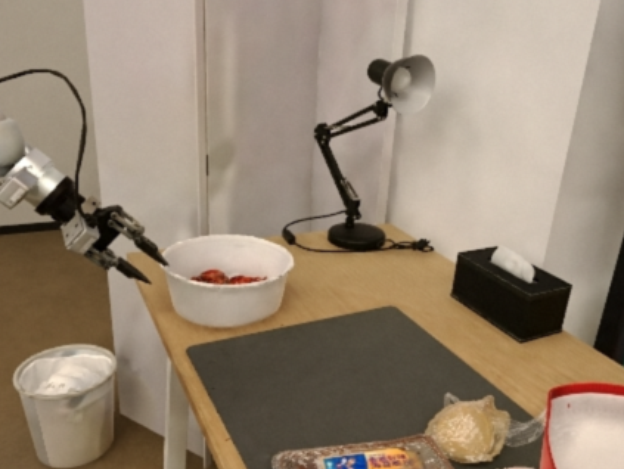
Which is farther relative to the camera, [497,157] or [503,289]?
[497,157]

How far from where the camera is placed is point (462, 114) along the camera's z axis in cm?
125.8

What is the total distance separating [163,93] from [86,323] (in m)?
1.372

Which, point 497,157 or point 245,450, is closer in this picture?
point 245,450

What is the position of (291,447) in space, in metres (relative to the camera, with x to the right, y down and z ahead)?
(-0.025, 0.270, 0.725)

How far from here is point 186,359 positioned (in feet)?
2.979

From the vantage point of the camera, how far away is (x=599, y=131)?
3.365ft

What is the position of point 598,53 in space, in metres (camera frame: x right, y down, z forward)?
(0.491, -0.310, 0.958)

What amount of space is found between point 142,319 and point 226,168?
54.3 centimetres

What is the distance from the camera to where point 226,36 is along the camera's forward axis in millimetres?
1351

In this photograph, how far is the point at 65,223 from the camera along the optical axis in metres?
0.880

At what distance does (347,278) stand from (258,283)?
0.301 meters

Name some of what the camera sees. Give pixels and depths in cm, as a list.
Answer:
- black tissue box (489, 283): 104.8 cm
- white round bowl (242, 260): 116.6 cm
- white trash bin (55, 404): 157.7 cm
- tied clear plastic bag (474, 440): 70.0 cm
- black desk lamp (399, 81): 116.7 cm

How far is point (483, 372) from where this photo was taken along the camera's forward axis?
901 mm

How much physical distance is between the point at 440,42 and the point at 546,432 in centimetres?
112.2

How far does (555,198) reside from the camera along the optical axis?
1.042 meters

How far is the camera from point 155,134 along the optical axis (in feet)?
4.770
